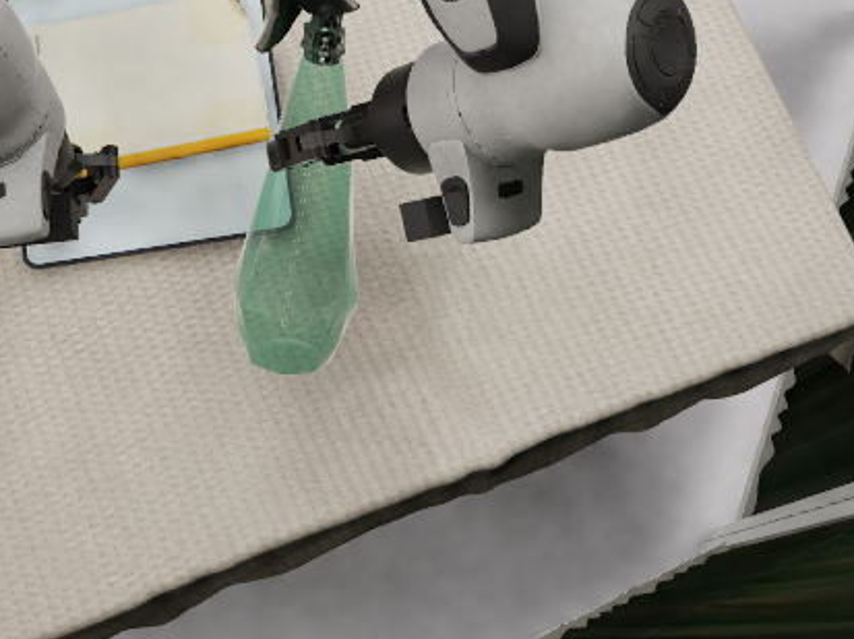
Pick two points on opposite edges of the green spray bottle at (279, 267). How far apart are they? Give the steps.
Physical size ≈ 8.9 cm
Edges: (236, 267), (355, 267)
Size in the image = 355 - 236 = 119 px
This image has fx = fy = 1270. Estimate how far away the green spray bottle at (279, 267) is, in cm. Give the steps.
Depth = focal length × physical size / size in the image = 1270 × 8.9 / 119 = 95.0 cm
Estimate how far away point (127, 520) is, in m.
1.004
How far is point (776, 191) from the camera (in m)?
1.160
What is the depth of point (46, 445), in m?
1.018
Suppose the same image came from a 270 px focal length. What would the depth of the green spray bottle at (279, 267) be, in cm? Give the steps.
Depth = focal length × physical size / size in the image = 270 × 8.9 / 119 = 20.2 cm
